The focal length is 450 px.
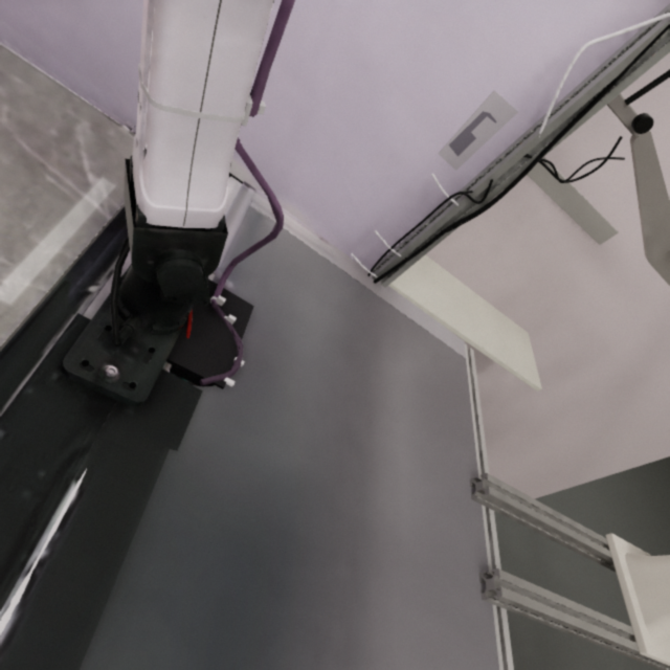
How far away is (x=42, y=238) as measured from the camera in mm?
423

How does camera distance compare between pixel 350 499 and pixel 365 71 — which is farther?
pixel 365 71

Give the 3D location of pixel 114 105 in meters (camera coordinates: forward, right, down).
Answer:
(0.621, -0.301, -0.314)

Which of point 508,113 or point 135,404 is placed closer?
point 135,404

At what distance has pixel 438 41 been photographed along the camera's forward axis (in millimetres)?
522

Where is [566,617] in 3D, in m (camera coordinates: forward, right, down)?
(0.558, 0.285, 0.346)

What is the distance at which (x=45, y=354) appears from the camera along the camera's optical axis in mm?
384

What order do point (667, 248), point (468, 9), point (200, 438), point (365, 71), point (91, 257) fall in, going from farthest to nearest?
point (667, 248)
point (365, 71)
point (468, 9)
point (91, 257)
point (200, 438)

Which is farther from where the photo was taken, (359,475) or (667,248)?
(667,248)

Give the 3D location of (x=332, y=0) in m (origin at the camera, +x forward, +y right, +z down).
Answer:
(0.506, -0.003, -0.372)

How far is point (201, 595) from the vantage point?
0.348 meters

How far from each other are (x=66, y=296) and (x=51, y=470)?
0.548ft

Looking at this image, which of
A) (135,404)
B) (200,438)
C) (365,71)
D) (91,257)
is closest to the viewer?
(135,404)

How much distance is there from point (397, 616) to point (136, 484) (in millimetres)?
282

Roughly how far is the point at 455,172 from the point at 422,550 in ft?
1.598

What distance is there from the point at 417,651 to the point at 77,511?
33.8 centimetres

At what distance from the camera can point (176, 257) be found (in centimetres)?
32.4

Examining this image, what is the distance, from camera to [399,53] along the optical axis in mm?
536

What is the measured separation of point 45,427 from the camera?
0.343 m

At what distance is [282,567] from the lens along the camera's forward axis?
39.9 cm

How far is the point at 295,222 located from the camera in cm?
68.7

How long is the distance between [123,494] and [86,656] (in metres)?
0.102

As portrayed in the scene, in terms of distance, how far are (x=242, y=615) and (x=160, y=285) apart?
0.265 meters
